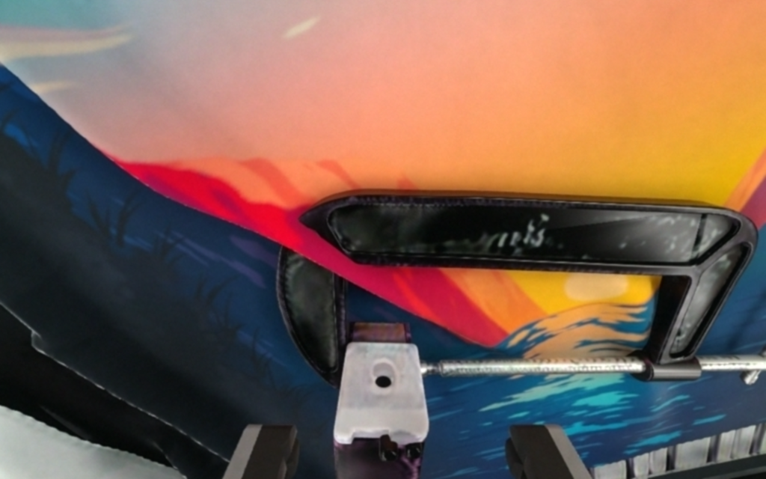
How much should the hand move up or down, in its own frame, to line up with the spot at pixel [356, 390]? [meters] Down: 0.036 m
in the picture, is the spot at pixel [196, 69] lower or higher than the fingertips Higher
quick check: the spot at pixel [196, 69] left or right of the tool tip Left
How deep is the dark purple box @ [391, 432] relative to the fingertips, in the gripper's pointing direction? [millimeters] Approx. 24 mm
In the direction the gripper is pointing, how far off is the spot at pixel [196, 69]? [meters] Approx. 0.105 m
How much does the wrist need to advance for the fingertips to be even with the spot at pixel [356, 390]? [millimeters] Approx. 45 mm
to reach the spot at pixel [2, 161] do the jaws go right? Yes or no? No
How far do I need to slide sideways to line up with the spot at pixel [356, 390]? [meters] Left: 0.021 m
